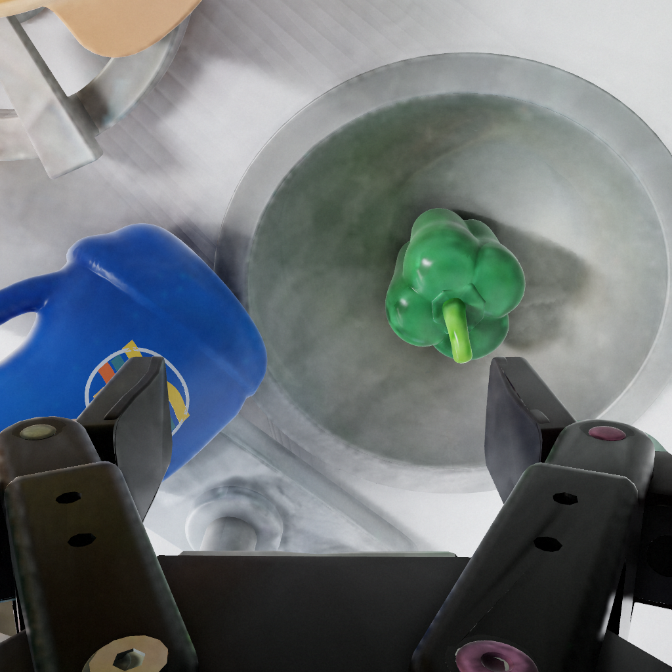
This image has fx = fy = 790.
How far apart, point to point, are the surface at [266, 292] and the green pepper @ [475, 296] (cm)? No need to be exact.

8 cm

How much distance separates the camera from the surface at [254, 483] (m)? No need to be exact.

0.30 m

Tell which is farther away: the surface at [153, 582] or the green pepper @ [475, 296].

the green pepper @ [475, 296]

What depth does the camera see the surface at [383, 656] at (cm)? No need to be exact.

6 cm

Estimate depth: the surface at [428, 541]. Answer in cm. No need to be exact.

32 cm

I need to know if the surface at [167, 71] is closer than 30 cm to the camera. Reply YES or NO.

YES

